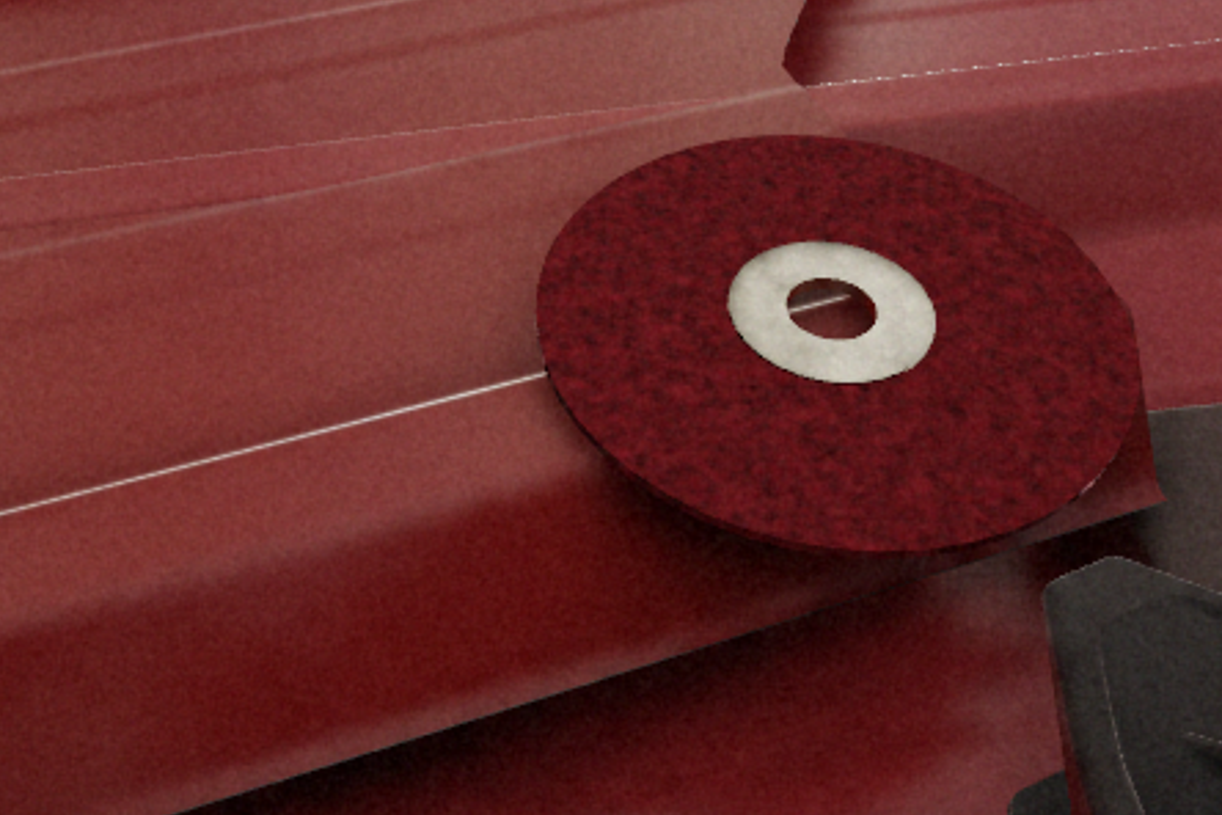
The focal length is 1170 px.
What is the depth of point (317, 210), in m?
0.267
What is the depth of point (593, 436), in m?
0.188
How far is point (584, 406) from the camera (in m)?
0.192
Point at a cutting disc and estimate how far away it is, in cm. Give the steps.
Pixel: (835, 430)
Opposite edges: (539, 272), (1131, 420)
Size in pixels = sqrt((1131 - 539)**2 + (420 - 272)**2) = 610 px
True size ~ 10.3 cm
Distance from the camera = focal length * true size / size in pixels = 1170 * 10.3 / 610 = 19.8 cm
